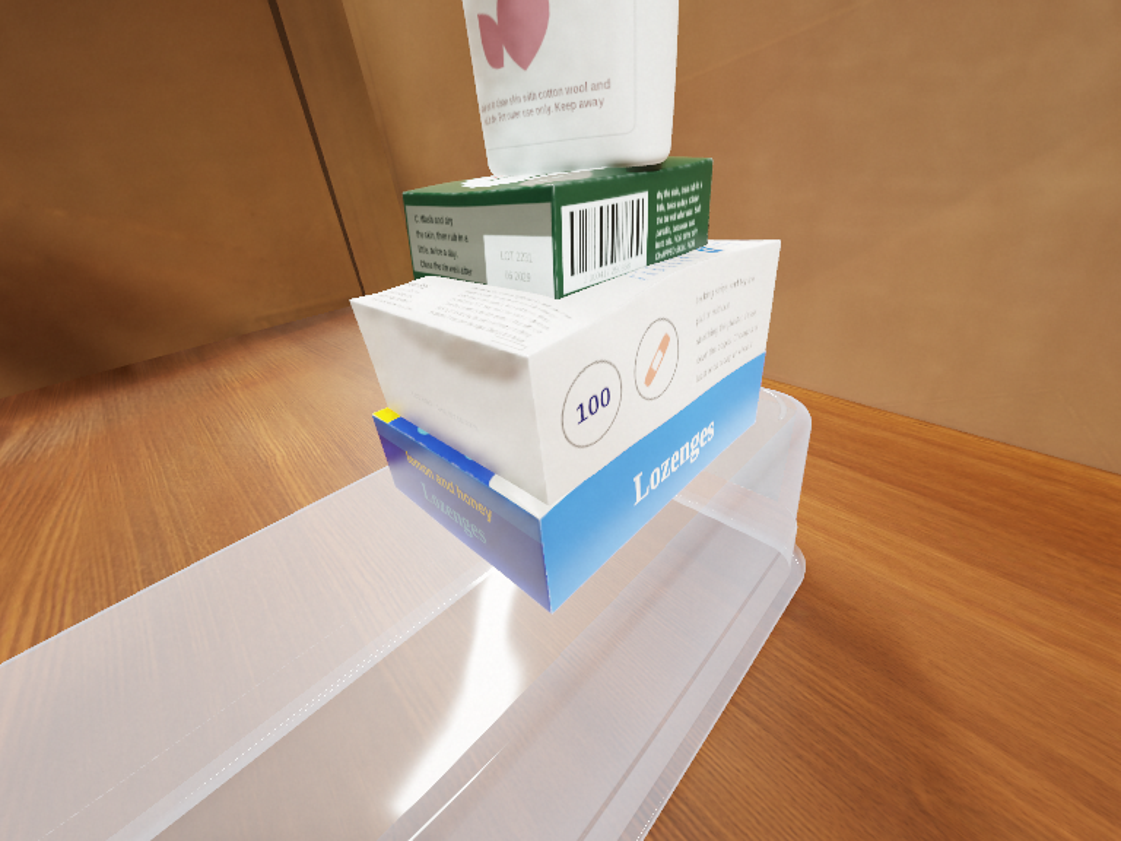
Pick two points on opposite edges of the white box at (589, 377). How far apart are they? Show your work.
Physical size ≈ 12.0 cm
Opposite edges: (386, 403), (755, 357)
Apparent size = sqrt((755 - 386)^2 + (403 - 357)^2) = 372 px
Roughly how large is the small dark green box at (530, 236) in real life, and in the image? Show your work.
Physical size ≈ 8.6 cm
Opposite edges: (410, 250), (709, 217)
Apparent size = sqrt((709 - 410)^2 + (250 - 217)^2) = 301 px
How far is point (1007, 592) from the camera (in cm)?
21.4
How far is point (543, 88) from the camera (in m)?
0.102
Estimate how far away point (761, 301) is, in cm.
14.5
